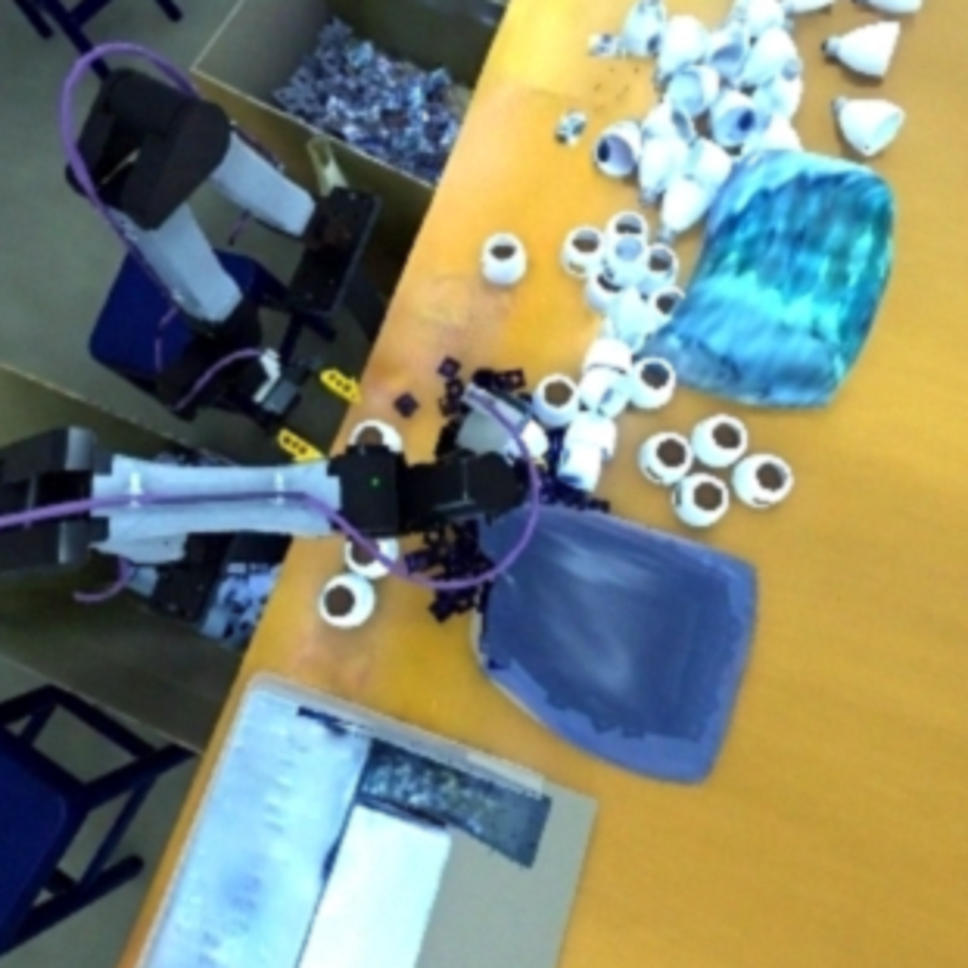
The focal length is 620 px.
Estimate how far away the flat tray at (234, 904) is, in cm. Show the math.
Physical size: about 16.1 cm
Edge pixels: (193, 848), (319, 898)
Size in the image = sqrt((319 - 193)^2 + (898 - 848)^2) = 136 px
Distance = focal length * physical size / size in the image = 620 * 16.1 / 136 = 73.4 cm
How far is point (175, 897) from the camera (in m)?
0.71
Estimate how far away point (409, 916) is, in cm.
69.9
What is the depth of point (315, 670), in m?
0.80
